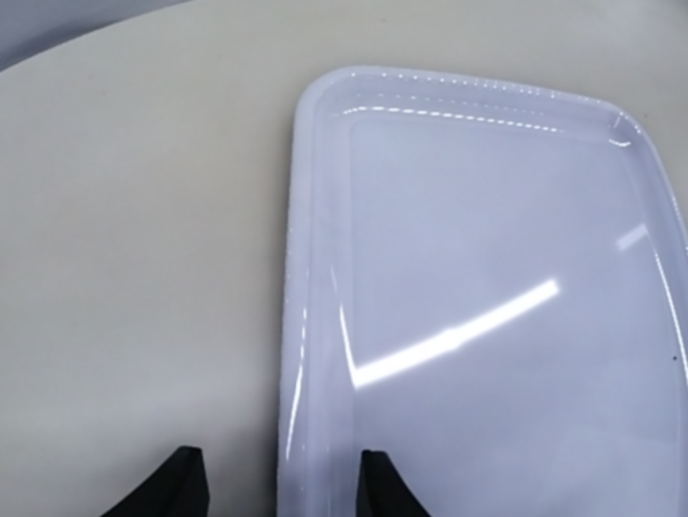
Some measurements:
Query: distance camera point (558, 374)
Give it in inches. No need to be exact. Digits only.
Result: 5
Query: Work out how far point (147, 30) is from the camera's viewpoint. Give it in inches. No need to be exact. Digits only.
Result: 7
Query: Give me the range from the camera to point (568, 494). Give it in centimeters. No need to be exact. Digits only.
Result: 11
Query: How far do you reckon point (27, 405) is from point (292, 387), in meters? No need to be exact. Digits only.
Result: 0.10
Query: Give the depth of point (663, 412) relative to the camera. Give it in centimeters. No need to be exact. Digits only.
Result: 12
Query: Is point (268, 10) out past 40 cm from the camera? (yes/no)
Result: no
